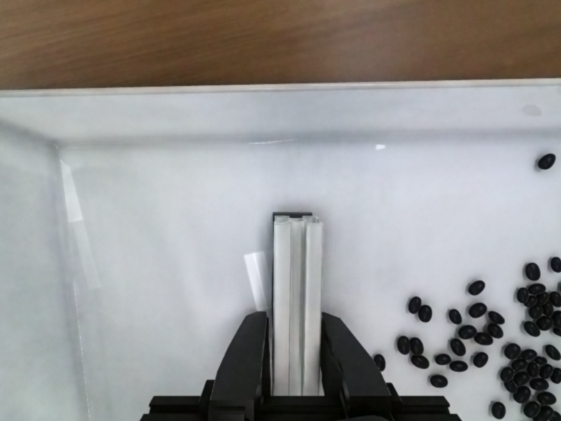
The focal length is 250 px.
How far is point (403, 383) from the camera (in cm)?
13.1
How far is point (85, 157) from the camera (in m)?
0.118
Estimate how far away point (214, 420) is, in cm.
7.1
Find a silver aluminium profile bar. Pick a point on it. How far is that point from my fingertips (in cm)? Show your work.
Where the fingertips would meet: pixel (293, 338), depth ≈ 11.8 cm
Silver aluminium profile bar: pixel (291, 340), depth ≈ 10.8 cm
Forward = object depth − fingertip depth = 10.8 − 11.8 = -1.0 cm
Right of the fingertips ≈ -0.1 cm
Down from the fingertips ≈ -0.5 cm
Straight-line distance = √(forward² + right² + down²) = √((-1.0)² + (-0.1)² + (-0.5)²) = 1.1 cm
